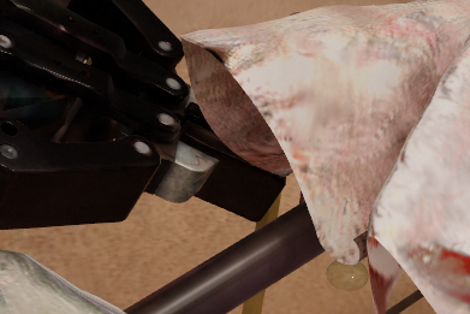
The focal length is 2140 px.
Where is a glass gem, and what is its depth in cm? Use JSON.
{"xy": [337, 279], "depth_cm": 100.5}
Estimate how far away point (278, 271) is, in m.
0.544
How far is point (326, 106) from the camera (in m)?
0.535
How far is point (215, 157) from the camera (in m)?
0.687
